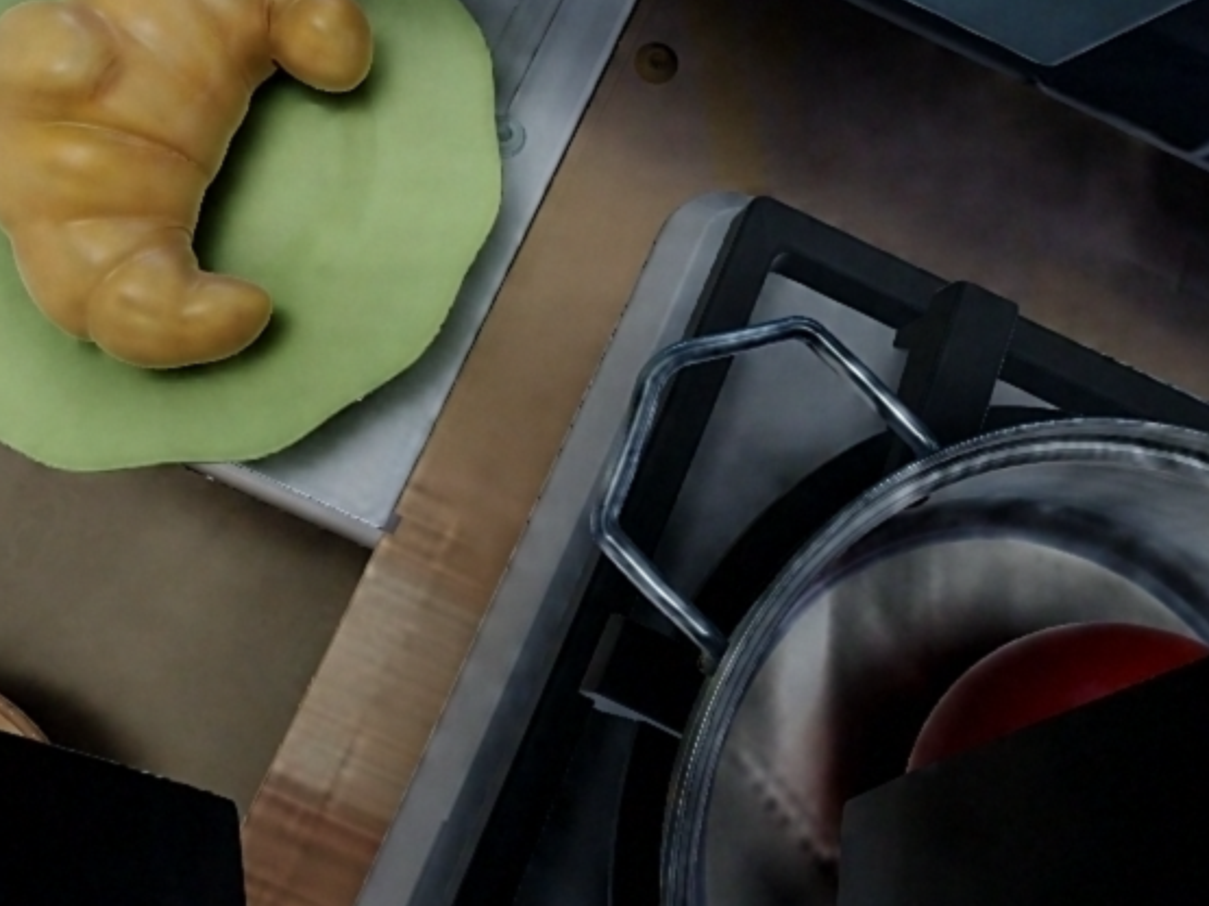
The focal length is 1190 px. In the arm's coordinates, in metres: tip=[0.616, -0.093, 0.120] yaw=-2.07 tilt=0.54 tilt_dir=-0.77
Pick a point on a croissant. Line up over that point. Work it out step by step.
Croissant: pixel (114, 114)
Where the gripper would land: (475, 742)
Gap right in the image ≈ -0.050 m
Gap up in the image ≈ 0.079 m
Image right, in the arm's axes = (cos(yaw), sin(yaw)) = (cos(-2.07), sin(-2.07)) = (-0.479, -0.878)
Image up, in the arm's axes = (-sin(yaw), cos(yaw)) = (0.878, -0.479)
Move = gap right * image right + gap up * image up = -0.050 * (-0.479, -0.878) + 0.079 * (0.878, -0.479) = (0.093, 0.006) m
Target = tip + move = (0.616, -0.093) + (0.093, 0.006) = (0.709, -0.087) m
Length of the move = sqrt(0.093^2 + 0.006^2) = 0.093 m
Lined up to begin with (within 0.02 m)? 0.093 >= 0.02, so no
